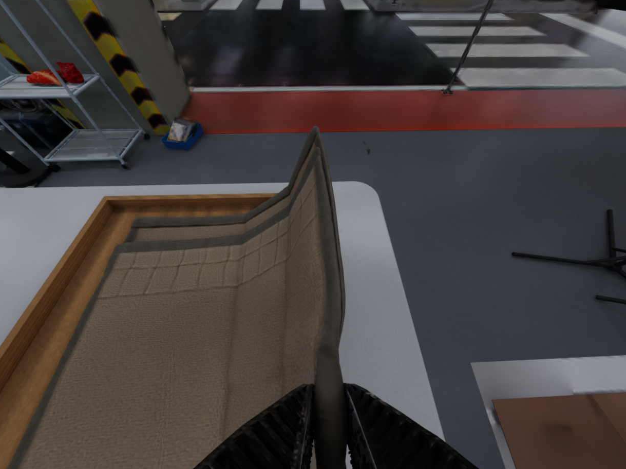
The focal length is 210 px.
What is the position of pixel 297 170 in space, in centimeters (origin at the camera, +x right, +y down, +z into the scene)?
(-1.7, -7.1, 22.8)

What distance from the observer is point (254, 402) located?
158 millimetres

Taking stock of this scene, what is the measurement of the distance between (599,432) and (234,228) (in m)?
1.460

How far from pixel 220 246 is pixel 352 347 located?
0.202m

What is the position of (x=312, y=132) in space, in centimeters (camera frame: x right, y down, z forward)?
(0.0, -9.7, 19.7)

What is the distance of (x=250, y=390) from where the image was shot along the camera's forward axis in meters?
0.168

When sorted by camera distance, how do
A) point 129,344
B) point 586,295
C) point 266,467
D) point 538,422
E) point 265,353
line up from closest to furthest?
point 266,467 < point 265,353 < point 129,344 < point 538,422 < point 586,295

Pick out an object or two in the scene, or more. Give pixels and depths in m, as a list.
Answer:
- wooden tray wall [73,257]: 0.261 m
- rack [12,16]: 0.985 m

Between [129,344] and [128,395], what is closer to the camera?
[128,395]

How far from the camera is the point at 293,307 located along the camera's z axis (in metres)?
0.157

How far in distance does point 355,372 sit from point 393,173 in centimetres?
157.0

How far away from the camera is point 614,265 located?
42.55 inches

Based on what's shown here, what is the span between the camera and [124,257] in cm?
26.3

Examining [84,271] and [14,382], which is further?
[84,271]

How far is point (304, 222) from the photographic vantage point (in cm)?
16.5

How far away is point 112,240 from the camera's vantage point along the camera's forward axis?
11.34 inches

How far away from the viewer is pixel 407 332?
0.232m

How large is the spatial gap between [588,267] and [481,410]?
104.8cm
